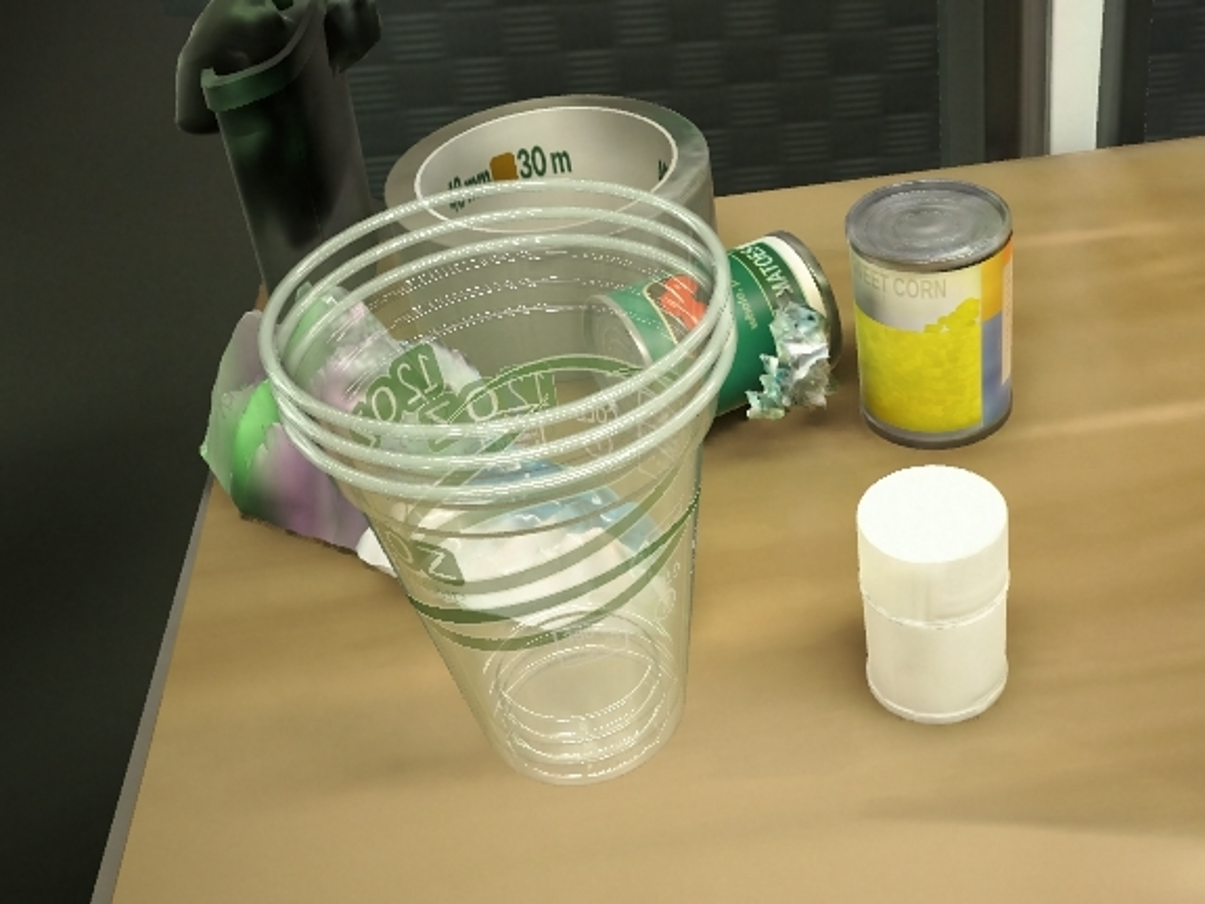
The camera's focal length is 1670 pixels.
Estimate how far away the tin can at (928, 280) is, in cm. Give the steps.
Physical span ≈ 7.9 cm
Edges: (928, 178), (928, 449)
Apparent span = 449 − 178 = 271 px
Distance from the camera = focal length × physical span ÷ apparent span = 1670 × 7.9 ÷ 271 = 48.7 cm
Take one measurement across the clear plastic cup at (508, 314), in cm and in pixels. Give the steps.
Physical span ≈ 9.3 cm
Edges: (257, 353), (729, 280)
Apparent span = √((729 − 257)² + (353 − 280)²) = 478 px
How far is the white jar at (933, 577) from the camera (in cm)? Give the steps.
Physical span ≈ 6.2 cm
Edges: (933, 467), (933, 723)
Apparent span = 723 − 467 = 256 px
Distance from the camera = focal length × physical span ÷ apparent span = 1670 × 6.2 ÷ 256 = 40.4 cm
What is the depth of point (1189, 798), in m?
0.379
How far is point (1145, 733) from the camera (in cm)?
39.6
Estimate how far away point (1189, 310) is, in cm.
53.6
